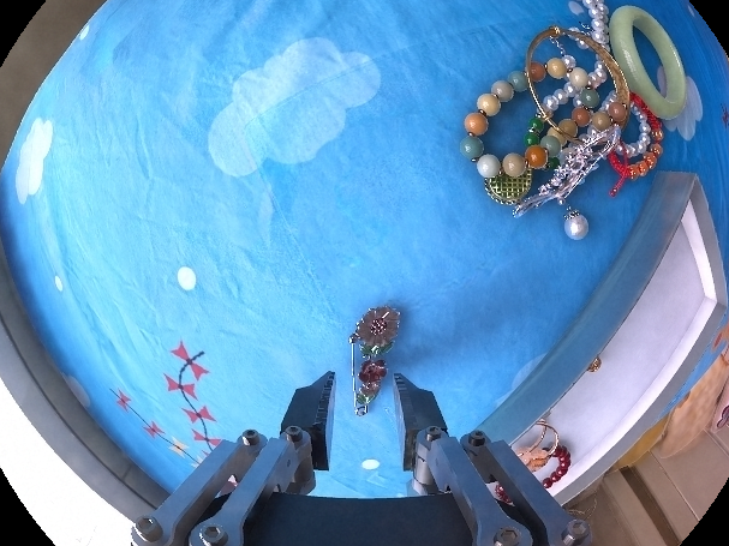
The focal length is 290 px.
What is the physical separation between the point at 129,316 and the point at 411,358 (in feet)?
0.60

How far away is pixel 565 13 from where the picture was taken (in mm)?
86

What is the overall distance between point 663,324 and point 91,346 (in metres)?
0.47

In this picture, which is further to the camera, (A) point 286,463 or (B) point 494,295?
(B) point 494,295

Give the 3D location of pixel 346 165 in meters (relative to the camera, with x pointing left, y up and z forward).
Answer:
(0.008, 0.047, 0.120)

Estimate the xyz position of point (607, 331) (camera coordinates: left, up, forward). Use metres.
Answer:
(-0.129, -0.032, 0.113)

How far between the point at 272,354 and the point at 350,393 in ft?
0.16

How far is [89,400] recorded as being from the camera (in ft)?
0.59

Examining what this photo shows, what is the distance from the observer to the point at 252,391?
0.16 m

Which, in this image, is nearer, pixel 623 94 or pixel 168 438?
pixel 623 94

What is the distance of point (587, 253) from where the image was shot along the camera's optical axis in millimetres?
130

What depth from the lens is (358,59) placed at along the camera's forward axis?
10.4 cm

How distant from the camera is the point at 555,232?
12.7 cm

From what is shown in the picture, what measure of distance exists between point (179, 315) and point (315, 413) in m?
0.11

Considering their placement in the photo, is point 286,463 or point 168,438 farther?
point 168,438

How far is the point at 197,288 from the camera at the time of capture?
5.45 inches

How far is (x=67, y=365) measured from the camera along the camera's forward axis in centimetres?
16.8
